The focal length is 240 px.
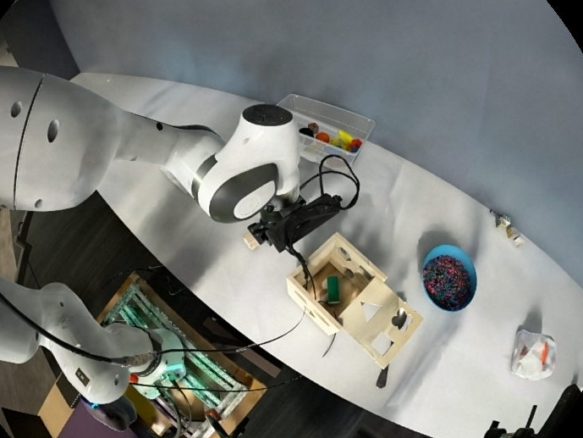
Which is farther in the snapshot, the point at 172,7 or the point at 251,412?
the point at 251,412

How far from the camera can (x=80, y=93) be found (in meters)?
0.107

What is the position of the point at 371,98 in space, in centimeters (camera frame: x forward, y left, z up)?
(68.5, -26.4, 39.3)

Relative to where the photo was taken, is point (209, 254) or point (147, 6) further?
point (147, 6)

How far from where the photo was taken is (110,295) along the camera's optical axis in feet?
5.043

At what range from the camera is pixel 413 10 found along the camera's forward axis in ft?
1.263

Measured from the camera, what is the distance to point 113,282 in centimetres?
159.7

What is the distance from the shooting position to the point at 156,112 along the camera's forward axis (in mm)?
1006

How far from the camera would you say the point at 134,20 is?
0.861 meters

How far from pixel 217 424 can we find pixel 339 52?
1105 mm

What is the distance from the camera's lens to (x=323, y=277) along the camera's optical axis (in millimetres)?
567

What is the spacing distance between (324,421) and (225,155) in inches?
64.25

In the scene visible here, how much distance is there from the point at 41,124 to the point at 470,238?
0.915 meters

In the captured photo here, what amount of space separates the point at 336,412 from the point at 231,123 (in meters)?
1.730

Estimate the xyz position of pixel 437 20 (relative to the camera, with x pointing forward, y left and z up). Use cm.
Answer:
(37.0, -37.1, 49.4)

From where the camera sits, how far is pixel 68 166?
10.7cm

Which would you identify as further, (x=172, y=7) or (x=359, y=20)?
(x=172, y=7)
